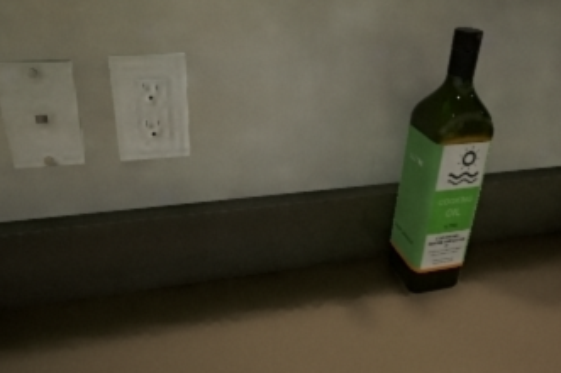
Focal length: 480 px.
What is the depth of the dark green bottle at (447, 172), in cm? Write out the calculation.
True size ≈ 9.3 cm
Opposite edges: (401, 164), (482, 178)
Size in pixels = √((482 − 401)² + (178 − 164)²) = 82 px
Distance from the camera = focal length × true size / size in pixels = 480 × 9.3 / 82 = 54.4 cm
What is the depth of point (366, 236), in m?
0.655
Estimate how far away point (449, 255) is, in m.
0.591
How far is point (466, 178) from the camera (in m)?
0.546
